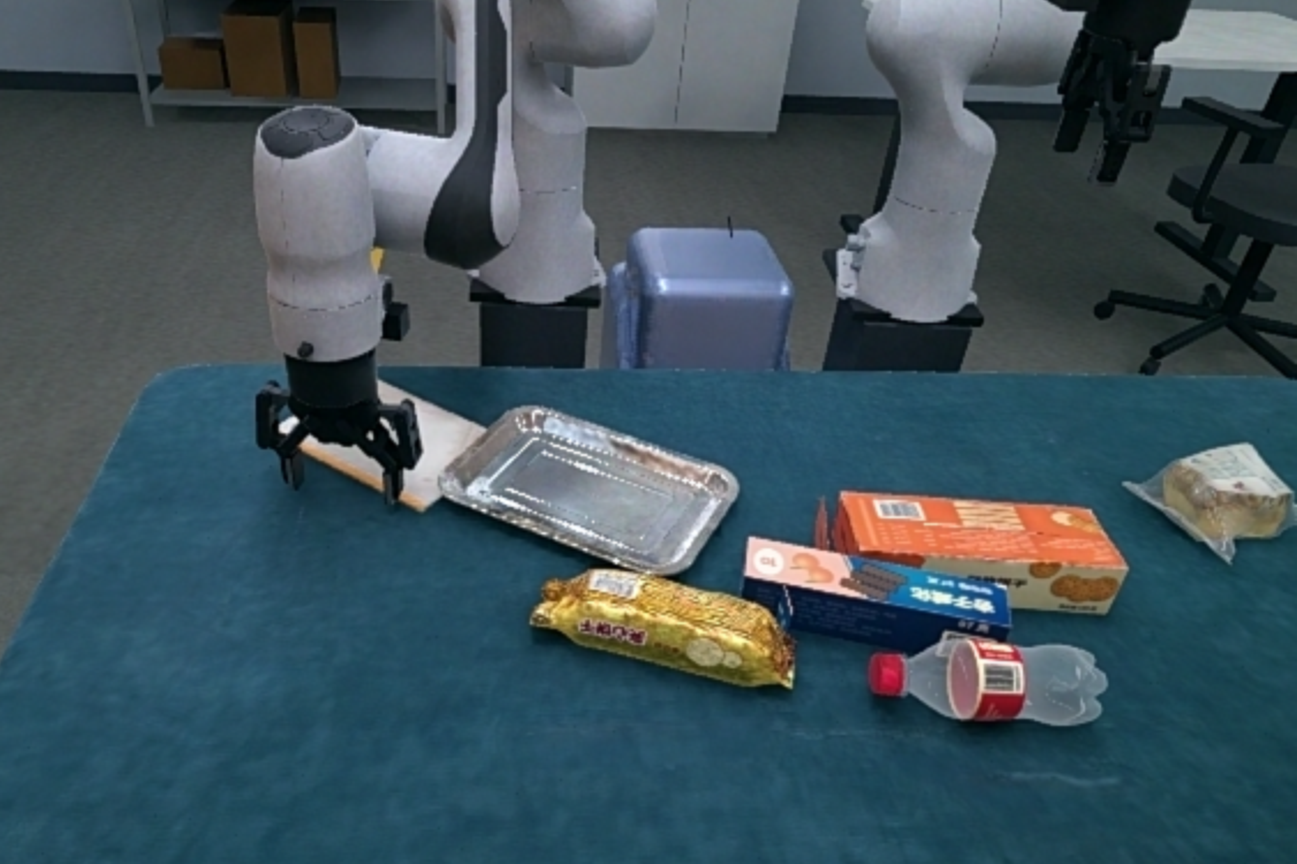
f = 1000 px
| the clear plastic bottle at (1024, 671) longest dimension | 142 millimeters |
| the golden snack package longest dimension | 206 millimeters |
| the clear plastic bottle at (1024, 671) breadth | 53 millimeters |
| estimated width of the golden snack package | 64 millimeters |
